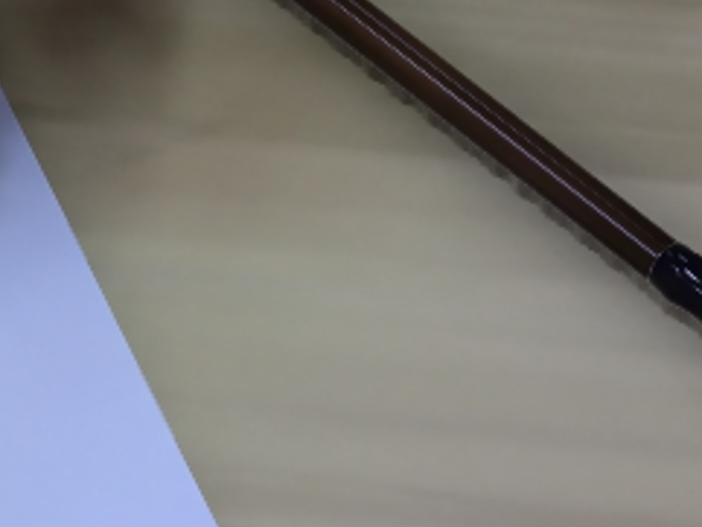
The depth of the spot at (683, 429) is 59.4 cm.
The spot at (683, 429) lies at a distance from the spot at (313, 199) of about 7.1 cm.
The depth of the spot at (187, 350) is 60.5 cm.
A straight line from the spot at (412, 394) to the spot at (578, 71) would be 6.7 cm long.
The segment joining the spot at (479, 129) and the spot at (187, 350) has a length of 5.8 cm.
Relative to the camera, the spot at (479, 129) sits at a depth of 61.9 cm.
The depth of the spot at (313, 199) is 62.2 cm.
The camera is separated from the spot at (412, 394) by 59.9 cm.
